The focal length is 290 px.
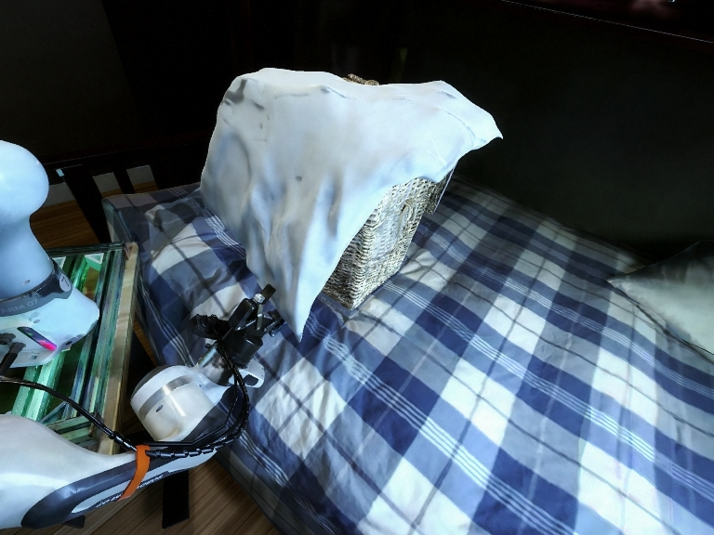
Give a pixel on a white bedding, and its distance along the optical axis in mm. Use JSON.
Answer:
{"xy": [320, 156], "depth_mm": 479}

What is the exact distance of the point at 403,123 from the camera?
0.452m

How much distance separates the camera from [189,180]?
1184 millimetres

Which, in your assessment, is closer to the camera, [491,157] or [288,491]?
[288,491]

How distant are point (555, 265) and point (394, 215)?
81.2 centimetres

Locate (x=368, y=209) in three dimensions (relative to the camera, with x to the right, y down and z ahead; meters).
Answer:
(0.019, -0.094, 0.474)

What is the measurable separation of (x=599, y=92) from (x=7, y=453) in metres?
1.984

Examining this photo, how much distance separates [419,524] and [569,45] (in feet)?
5.985

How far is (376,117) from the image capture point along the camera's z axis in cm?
45.5

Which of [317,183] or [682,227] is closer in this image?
[317,183]

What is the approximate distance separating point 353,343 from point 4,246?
66.0 cm

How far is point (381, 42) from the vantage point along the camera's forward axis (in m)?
1.812

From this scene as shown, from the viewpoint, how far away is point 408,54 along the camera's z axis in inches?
68.53

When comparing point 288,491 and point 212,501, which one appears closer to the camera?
point 288,491

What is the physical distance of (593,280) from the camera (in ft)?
3.647

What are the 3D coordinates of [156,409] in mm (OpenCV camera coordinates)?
(-324, 230, 476)

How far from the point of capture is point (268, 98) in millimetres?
518

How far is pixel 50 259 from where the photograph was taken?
53.1 cm
